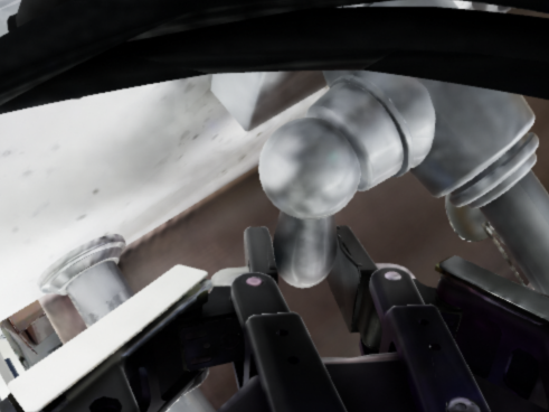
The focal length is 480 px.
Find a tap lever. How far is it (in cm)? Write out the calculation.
Position in the image: (309, 192)
Endpoints: (265, 144), (348, 201)
Apparent span = √((348 - 265)² + (201 - 144)²) = 101 px
Real span ≈ 2.4 cm
Depth = focal length × real span / apparent span = 480 × 2.4 / 101 = 11.4 cm
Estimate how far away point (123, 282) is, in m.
0.21
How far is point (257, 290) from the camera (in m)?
0.12
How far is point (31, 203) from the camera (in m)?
0.14
